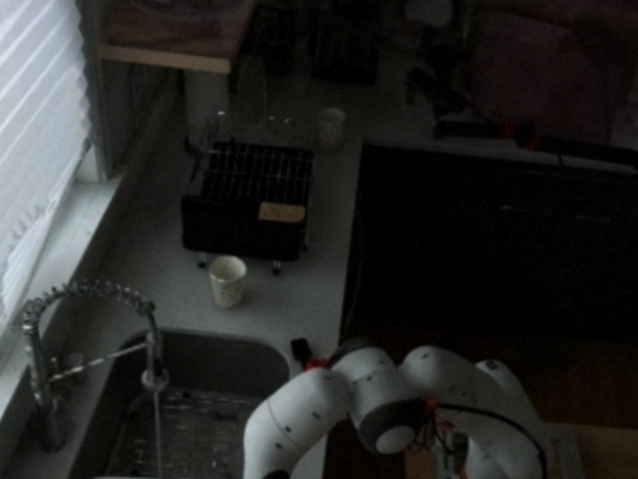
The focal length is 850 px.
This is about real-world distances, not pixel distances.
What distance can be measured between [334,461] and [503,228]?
0.975m

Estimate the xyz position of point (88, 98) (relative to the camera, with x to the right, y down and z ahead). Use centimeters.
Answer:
(-54.1, -33.0, 200.4)

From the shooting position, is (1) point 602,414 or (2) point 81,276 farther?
(1) point 602,414

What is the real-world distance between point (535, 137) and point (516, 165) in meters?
0.833

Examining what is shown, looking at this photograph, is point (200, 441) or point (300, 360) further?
point (200, 441)

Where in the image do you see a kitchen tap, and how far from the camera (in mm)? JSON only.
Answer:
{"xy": [153, 377], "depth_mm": 1676}

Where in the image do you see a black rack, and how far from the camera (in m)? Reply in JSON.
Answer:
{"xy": [222, 213], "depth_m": 2.147}

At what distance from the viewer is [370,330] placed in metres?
3.320

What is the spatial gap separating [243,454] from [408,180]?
3.875ft

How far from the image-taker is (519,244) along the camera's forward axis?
117.82 inches

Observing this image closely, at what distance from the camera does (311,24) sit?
2.988 metres

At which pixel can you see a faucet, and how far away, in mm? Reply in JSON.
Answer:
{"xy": [51, 424], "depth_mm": 1715}

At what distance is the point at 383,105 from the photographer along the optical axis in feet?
9.353

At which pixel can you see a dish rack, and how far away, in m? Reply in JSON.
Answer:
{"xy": [250, 162], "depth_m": 2.470}

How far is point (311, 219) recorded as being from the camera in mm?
2379

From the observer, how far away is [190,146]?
8.458 ft

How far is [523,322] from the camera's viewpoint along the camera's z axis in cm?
323.8

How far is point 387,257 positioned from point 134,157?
3.526 feet

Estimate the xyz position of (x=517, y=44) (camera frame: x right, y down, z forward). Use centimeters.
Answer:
(60.8, -59.7, 258.1)

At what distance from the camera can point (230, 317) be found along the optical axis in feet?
6.824
